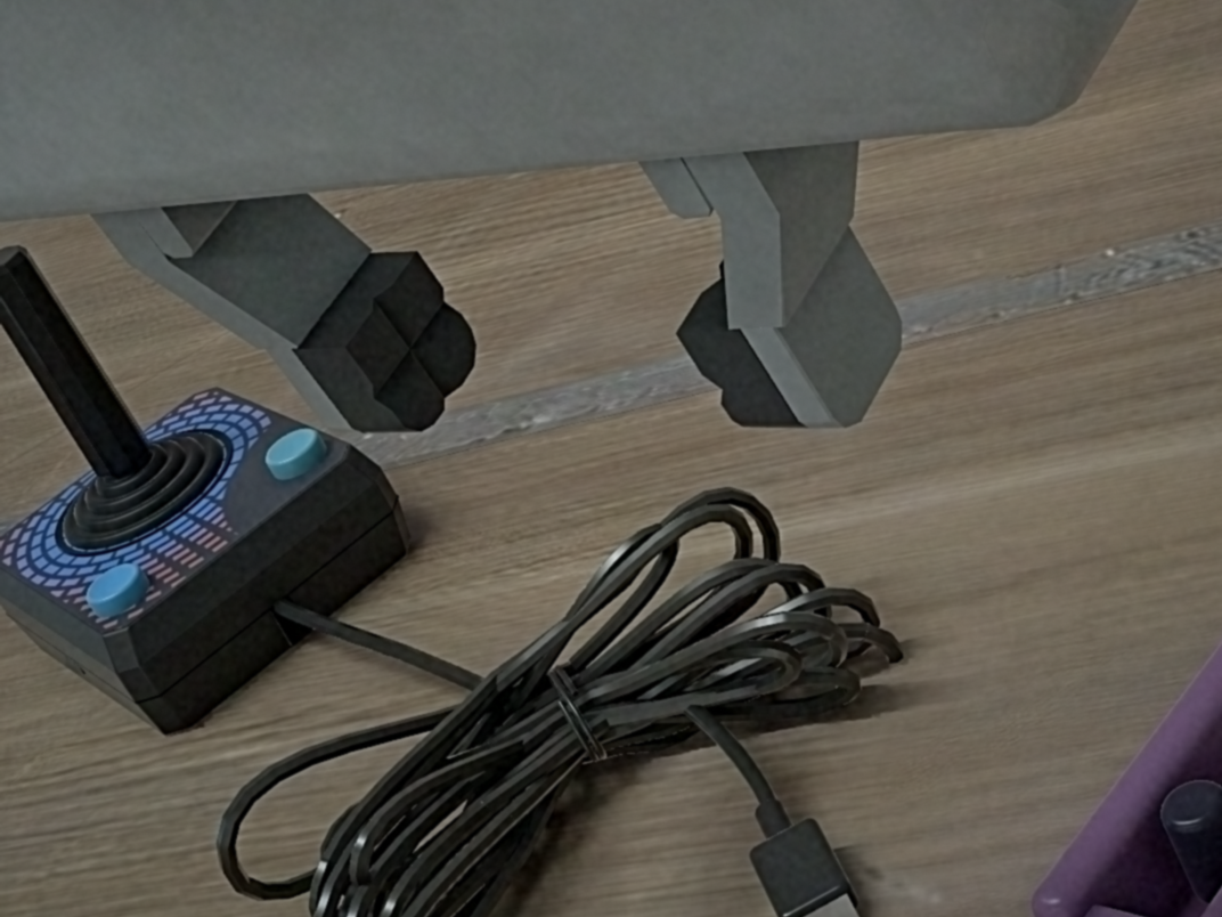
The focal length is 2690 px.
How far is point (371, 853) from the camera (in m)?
0.521
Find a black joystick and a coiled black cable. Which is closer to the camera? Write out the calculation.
Black joystick: at (255, 496), depth ≈ 68.4 cm
Coiled black cable: at (534, 761), depth ≈ 56.1 cm
Comparison: 56.1 < 68.4
Closer to the camera: coiled black cable
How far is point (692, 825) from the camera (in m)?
0.551
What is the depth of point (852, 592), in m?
0.561
